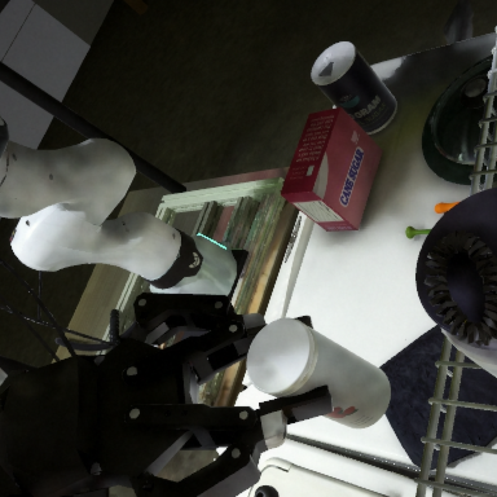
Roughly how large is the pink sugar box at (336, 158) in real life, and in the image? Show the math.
Physical size: about 17.2 cm
Endpoints: (315, 222), (350, 117)
Size in pixels = sqrt((350 - 315)^2 + (222 - 117)^2) = 111 px
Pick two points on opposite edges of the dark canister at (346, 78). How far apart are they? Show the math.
Physical size: about 15.7 cm
Endpoints: (323, 52), (387, 124)
Size in pixels = sqrt((387 - 323)^2 + (124 - 52)^2) = 96 px
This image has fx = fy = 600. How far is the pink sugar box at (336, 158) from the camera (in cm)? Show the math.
Depth = focal length * physical size / size in pixels = 600 * 17.2 / 111 = 93.0 cm
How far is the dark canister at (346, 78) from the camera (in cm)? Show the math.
Depth = focal length * physical size / size in pixels = 600 * 15.7 / 96 = 98.1 cm
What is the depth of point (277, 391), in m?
0.304
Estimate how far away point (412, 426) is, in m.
0.723
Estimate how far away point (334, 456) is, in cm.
78.6
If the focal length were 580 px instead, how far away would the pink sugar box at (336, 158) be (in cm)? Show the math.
Depth = focal length * physical size / size in pixels = 580 * 17.2 / 111 = 89.9 cm
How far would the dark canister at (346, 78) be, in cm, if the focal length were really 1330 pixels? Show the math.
Depth = focal length * physical size / size in pixels = 1330 * 15.7 / 96 = 217.5 cm
